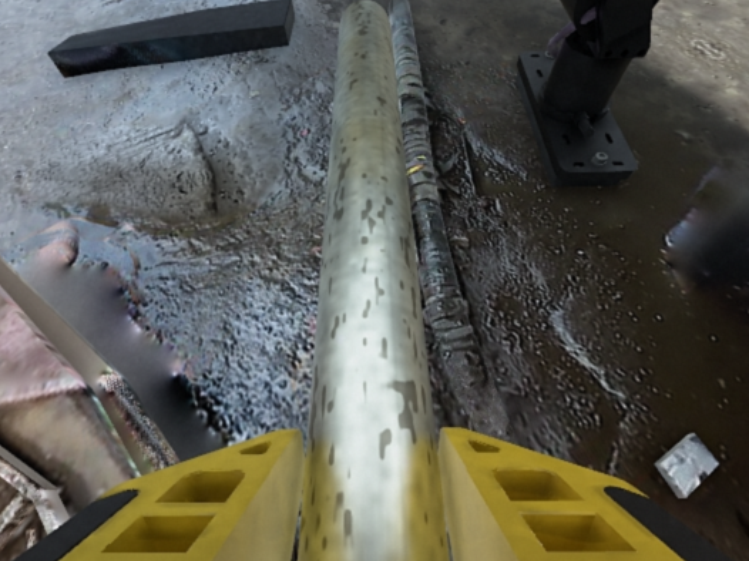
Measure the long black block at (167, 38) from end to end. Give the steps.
Physical span ≈ 30.1 cm
Edges: (48, 56), (294, 20)
Span in pixels = sqrt((294 - 48)^2 + (56 - 20)^2) = 249 px
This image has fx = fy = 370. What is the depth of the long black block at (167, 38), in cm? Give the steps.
Distance = focal length * physical span / span in pixels = 370 * 30.1 / 249 = 44.7 cm
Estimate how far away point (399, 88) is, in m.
0.413
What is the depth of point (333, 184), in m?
0.140
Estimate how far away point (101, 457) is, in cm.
15.4
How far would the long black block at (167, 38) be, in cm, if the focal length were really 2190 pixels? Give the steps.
Distance = focal length * physical span / span in pixels = 2190 * 30.1 / 249 = 264.7 cm
